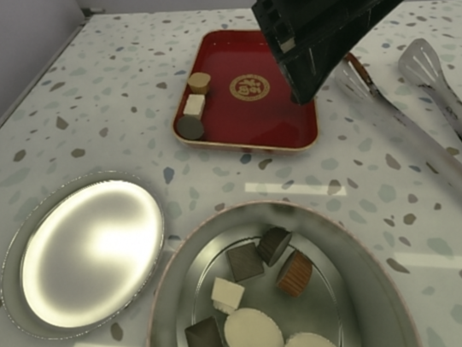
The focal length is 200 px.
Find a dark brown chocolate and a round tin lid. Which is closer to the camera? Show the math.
Dark brown chocolate: pixel (270, 245), depth ≈ 14.9 cm
Round tin lid: pixel (114, 242), depth ≈ 19.1 cm
Depths: 14.9 < 19.1
Closer: dark brown chocolate
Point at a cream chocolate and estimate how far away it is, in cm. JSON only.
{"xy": [195, 100], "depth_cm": 26.4}
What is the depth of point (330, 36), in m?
0.158
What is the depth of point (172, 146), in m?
0.246
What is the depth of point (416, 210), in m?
0.190
